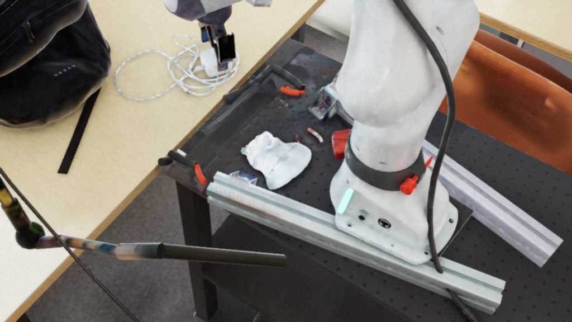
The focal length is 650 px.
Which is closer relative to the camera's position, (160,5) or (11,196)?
(11,196)

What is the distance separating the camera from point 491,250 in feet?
3.744

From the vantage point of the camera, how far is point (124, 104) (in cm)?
131.1

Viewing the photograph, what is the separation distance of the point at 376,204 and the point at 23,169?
658 mm

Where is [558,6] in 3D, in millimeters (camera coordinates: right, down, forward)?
(655, -372, 1563)

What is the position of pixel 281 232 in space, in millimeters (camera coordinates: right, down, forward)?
(-7, 125, 1142)

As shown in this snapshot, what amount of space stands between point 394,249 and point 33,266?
1.974 feet

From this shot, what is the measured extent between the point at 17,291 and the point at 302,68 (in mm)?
706

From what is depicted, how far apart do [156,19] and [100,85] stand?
0.268 m

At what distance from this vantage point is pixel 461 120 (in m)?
1.697

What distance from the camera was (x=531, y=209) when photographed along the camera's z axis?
3.926 ft

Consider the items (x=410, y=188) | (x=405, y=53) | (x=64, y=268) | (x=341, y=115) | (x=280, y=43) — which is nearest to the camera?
(x=405, y=53)

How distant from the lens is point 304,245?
112.9 cm

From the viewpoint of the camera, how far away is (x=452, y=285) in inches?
41.22

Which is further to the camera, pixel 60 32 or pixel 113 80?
pixel 113 80

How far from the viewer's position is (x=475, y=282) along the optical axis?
106.4cm

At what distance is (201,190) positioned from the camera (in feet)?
3.893
